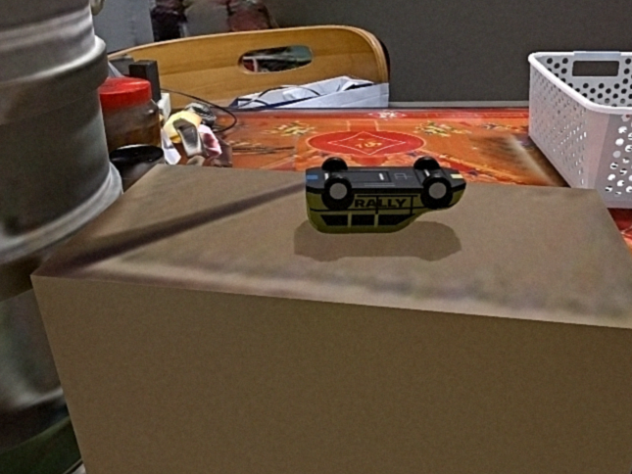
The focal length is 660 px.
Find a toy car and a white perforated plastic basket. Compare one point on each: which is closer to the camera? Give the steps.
Toy car: pixel (371, 191), depth: about 26.7 cm
White perforated plastic basket: pixel (602, 148), depth: about 74.3 cm
Compare the depths: 26.7 < 74.3
Closer to the camera: toy car
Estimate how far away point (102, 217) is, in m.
0.294
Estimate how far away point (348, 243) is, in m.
0.269
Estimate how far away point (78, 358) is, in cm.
25.9
